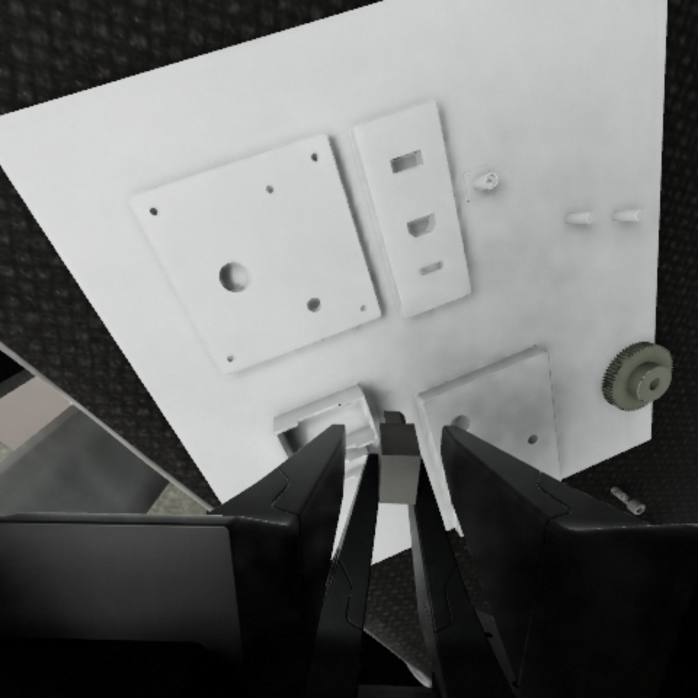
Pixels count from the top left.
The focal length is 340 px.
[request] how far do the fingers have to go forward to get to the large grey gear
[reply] Around 0.182 metres
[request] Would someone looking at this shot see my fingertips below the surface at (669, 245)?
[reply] Yes
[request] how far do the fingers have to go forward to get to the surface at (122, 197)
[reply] Around 0.096 metres
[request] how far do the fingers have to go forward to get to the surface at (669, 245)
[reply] Around 0.196 metres
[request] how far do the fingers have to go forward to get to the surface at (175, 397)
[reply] Around 0.108 metres
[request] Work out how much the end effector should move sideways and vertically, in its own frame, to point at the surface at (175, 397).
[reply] Left: 0.132 metres, down: 0.033 metres
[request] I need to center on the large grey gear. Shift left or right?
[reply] Right
